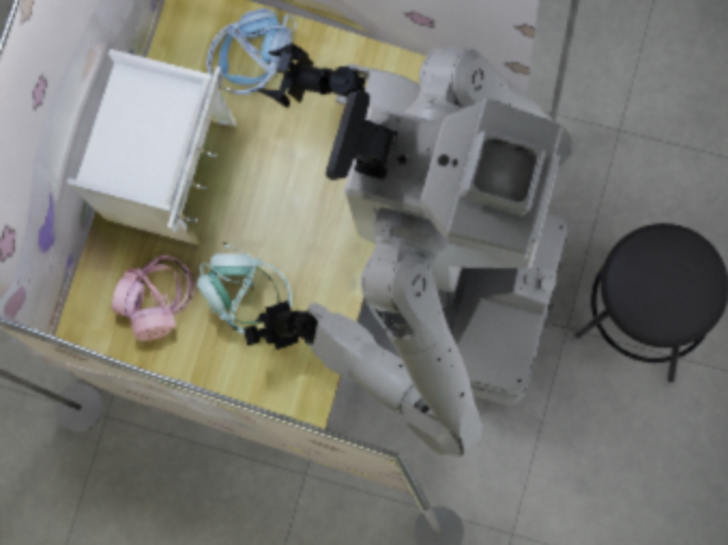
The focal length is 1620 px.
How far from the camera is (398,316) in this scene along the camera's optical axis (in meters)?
3.252

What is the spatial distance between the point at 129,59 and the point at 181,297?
2.052 ft

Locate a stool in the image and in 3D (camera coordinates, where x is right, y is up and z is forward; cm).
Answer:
(664, 271), at (76.7, 0.3, 415.4)

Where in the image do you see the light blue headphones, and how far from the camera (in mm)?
(252,26), 3956 mm

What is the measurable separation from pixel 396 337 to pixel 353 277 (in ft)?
2.286

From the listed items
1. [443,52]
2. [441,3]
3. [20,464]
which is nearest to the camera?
[443,52]

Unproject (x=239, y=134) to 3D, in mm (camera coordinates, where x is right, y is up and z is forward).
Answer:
(-309, 344, 4005)

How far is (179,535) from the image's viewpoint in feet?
14.988

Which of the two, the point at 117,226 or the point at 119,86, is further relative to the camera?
the point at 117,226

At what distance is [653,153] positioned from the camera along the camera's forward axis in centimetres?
468.9

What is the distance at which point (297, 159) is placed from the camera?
3.983 metres

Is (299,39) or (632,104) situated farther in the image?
(632,104)

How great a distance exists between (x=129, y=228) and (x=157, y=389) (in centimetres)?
43.5

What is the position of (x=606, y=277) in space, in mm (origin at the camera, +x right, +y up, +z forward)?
(621, -14, 4167)

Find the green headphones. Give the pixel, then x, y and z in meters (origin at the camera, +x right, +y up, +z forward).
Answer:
(209, 286), at (-0.362, -0.033, 3.778)

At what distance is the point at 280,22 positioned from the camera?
4052 mm

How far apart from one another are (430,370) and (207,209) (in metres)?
0.945

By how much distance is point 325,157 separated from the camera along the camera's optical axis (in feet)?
13.058

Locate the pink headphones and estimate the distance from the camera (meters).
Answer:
[134, 292], 3.857 meters

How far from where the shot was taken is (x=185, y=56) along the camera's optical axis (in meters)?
4.050

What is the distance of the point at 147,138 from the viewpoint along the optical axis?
366.7 centimetres
